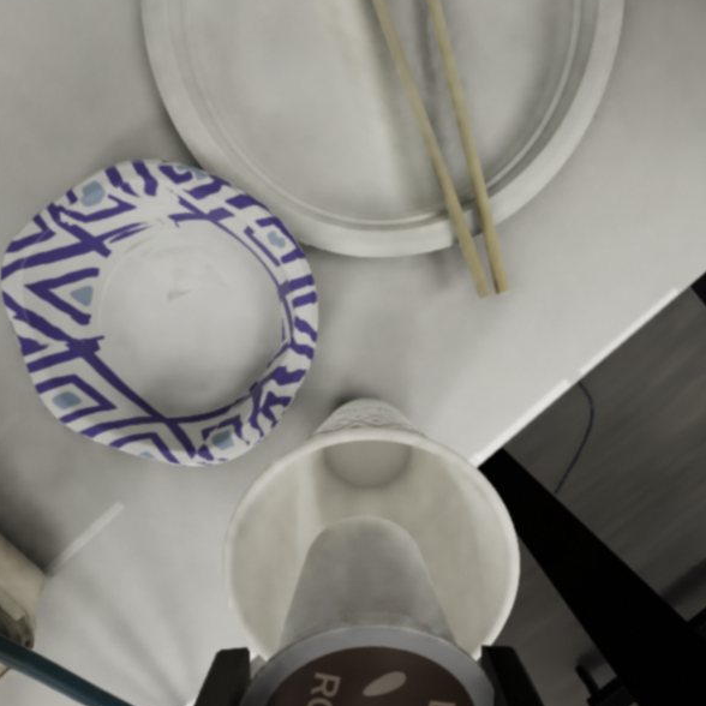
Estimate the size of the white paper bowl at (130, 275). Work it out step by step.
Physical size ~ 15.2 cm
Edge pixels: (13, 237), (302, 381)
Size in the image = sqrt((302 - 13)**2 + (381 - 237)**2) = 323 px
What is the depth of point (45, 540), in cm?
23.3
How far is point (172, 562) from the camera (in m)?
0.235
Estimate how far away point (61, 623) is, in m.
0.241
